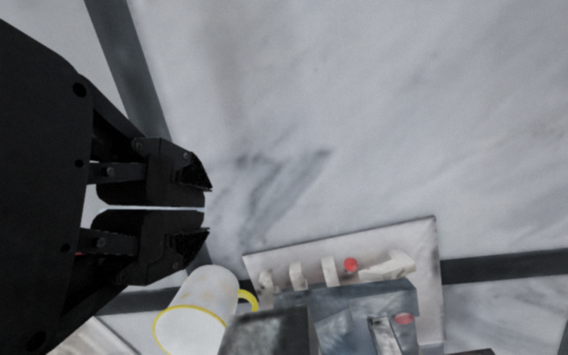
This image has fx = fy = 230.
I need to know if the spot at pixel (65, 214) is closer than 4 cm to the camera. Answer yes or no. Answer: No
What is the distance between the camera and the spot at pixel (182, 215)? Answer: 14.9 cm
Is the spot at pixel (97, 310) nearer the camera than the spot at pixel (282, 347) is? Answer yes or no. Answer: Yes
